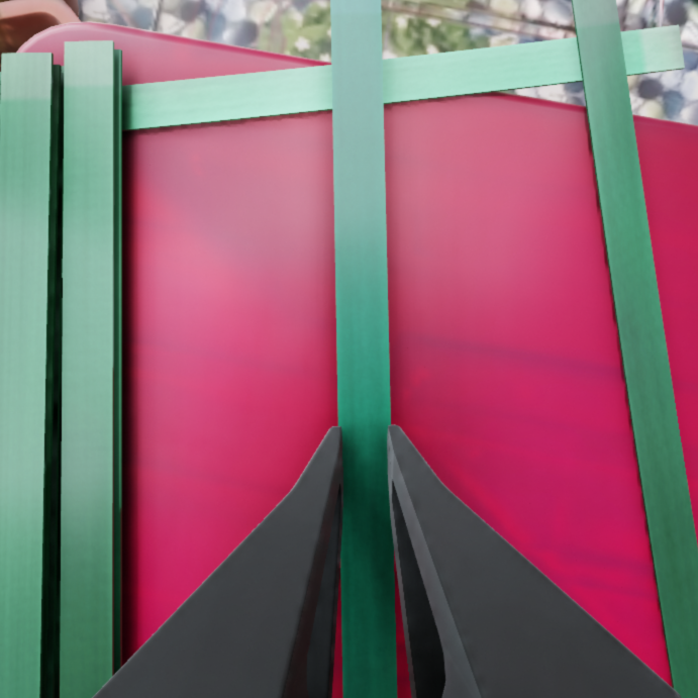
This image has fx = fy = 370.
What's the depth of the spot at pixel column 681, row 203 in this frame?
0.124 m
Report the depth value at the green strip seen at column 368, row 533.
0.109 m
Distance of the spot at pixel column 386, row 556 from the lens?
0.109 m
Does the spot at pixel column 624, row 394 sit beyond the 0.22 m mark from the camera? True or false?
false
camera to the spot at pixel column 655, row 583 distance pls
0.122 m
